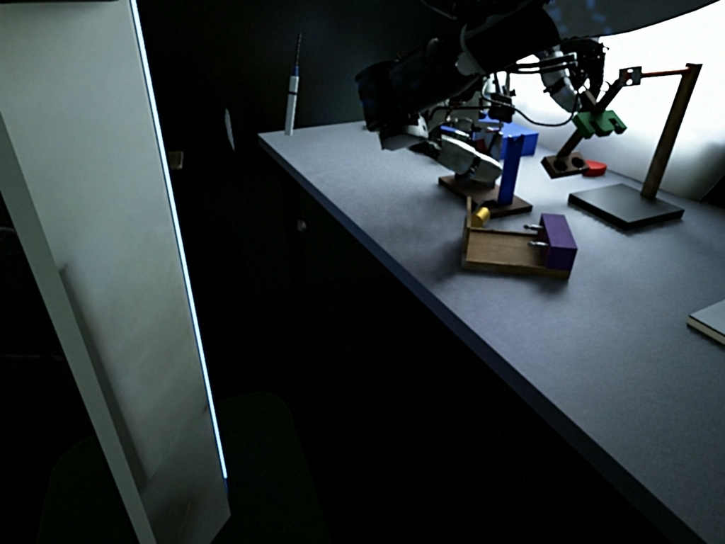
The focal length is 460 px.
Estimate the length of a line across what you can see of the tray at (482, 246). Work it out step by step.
Real span ≈ 14.9 cm
Edges: (463, 232), (576, 244)
Span in the image = √((576 - 463)² + (244 - 232)²) = 114 px
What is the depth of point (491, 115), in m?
0.57
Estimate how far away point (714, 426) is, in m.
0.42
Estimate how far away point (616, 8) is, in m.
0.31
